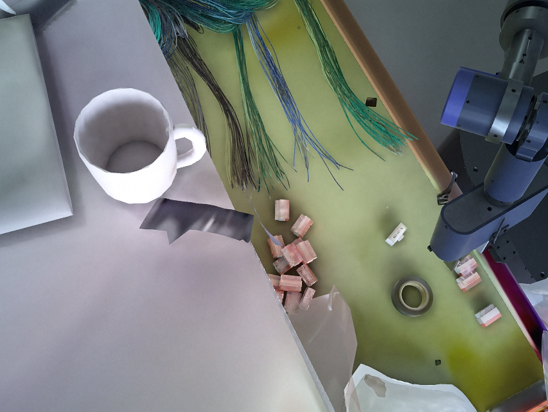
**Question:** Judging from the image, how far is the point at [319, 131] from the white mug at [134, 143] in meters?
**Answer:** 0.47 m

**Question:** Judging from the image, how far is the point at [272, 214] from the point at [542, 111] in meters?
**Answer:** 0.43 m

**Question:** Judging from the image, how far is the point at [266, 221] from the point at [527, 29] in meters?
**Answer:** 0.44 m

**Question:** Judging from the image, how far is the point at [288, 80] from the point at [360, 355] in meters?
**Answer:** 0.46 m

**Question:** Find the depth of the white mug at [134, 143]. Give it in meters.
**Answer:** 0.51 m

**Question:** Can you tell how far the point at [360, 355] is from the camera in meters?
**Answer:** 0.82 m

